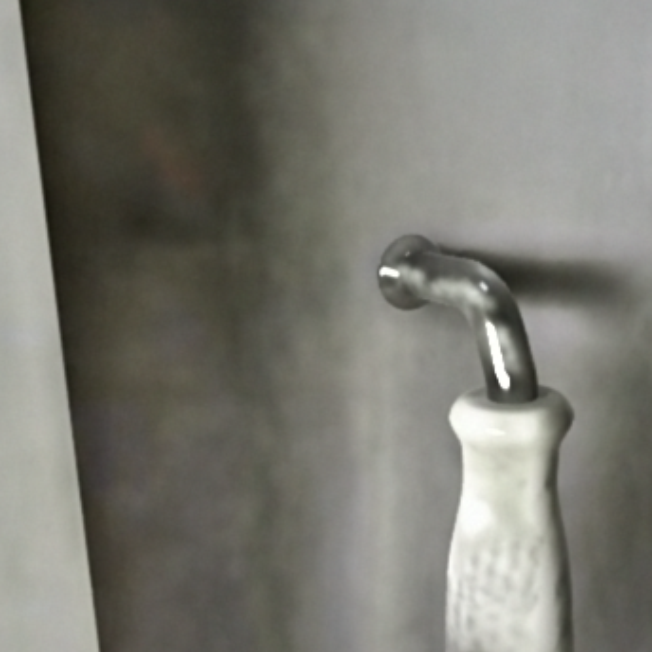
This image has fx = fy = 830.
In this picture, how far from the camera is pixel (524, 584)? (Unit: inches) 4.8
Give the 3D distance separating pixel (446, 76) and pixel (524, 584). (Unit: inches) 3.3
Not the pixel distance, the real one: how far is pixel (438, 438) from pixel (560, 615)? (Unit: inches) 1.6
